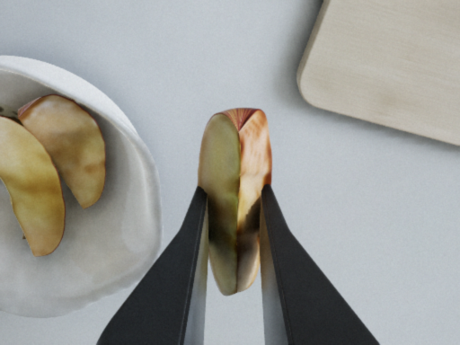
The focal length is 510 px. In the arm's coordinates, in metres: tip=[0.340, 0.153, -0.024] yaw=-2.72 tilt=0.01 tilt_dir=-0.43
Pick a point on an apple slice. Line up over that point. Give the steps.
Apple slice: pixel (66, 147)
Going straight down, the gripper lands at: (235, 107)
Gap right in the picture: about -0.074 m
Gap up in the picture: about -0.008 m
Picture right, in the arm's axes = (cos(yaw), sin(yaw)) = (cos(-2.72), sin(-2.72)) = (-0.912, -0.409)
Picture up, in the arm's axes = (-sin(yaw), cos(yaw)) = (0.409, -0.912)
Move = gap right * picture right + gap up * picture up = -0.074 * (-0.912, -0.409) + (-0.008) * (0.409, -0.912) = (0.064, 0.038) m
Goal = tip + move = (0.340, 0.153) + (0.064, 0.038) = (0.404, 0.191) m
Length of the move = sqrt(0.064^2 + 0.038^2) = 0.074 m
Lined up to begin with (within 0.02 m)? 0.074 >= 0.02, so no
